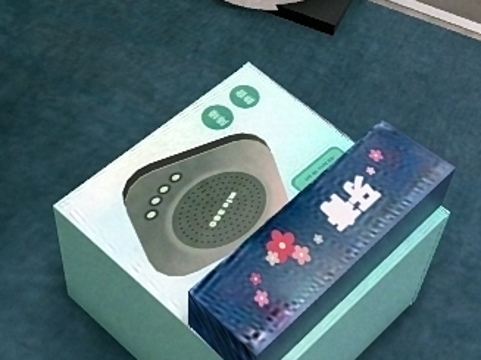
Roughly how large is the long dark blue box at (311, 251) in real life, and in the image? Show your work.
Actual size ≈ 16.3 cm
Edge pixels: (211, 348), (421, 145)
Apparent size = √((421 − 211)² + (348 − 145)²) = 292 px
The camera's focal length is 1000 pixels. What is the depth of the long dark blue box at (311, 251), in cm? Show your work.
Distance from the camera = focal length × actual size ÷ apparent size = 1000 × 16.3 ÷ 292 = 55.8 cm
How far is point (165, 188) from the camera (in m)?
0.575
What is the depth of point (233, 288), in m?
0.499
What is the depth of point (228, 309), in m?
0.492
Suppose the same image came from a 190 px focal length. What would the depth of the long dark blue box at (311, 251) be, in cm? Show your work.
Distance from the camera = focal length × actual size ÷ apparent size = 190 × 16.3 ÷ 292 = 10.6 cm
